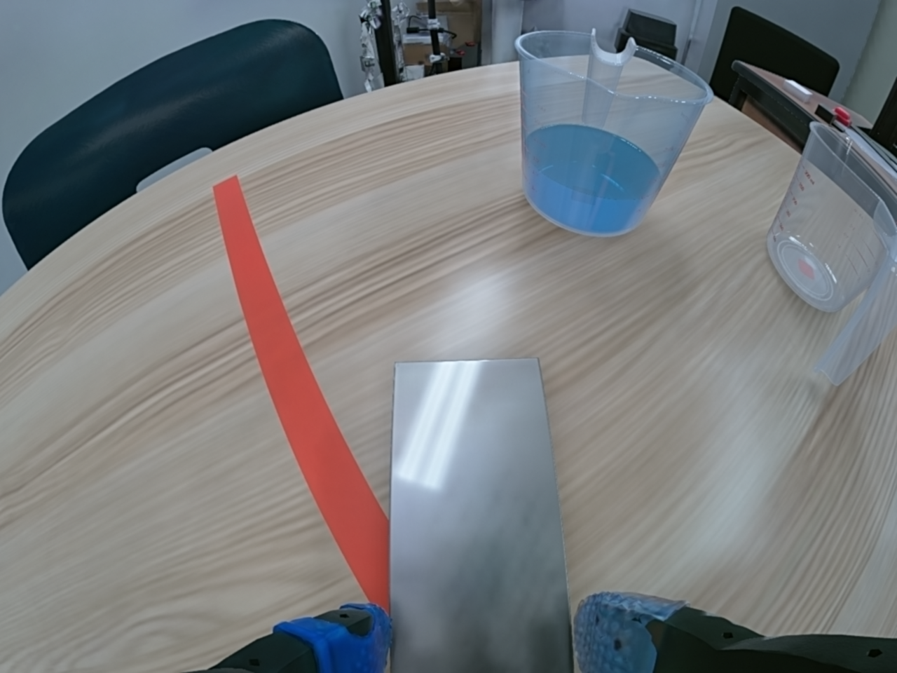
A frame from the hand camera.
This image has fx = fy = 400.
Q1. To center the gripper on the clear measuring cup seen at (590, 106), go left or right?
A1. With the gripper as reference, the clear measuring cup seen at (590, 106) sits to the right.

Q2. Tell me the along-axis distance from the gripper's tips to the clear measuring cup seen at (590, 106).
A2. The fingertips would draw even with the clear measuring cup seen at (590, 106) after a forward move of 37 millimeters.

Q3. How much up-down offset separates the clear measuring cup seen at (590, 106) from the TCP's approach line in the tool frame?
A3. In the end effector frame, the vertical misalignment between the approach axis and the clear measuring cup seen at (590, 106) is 156 millimeters up.

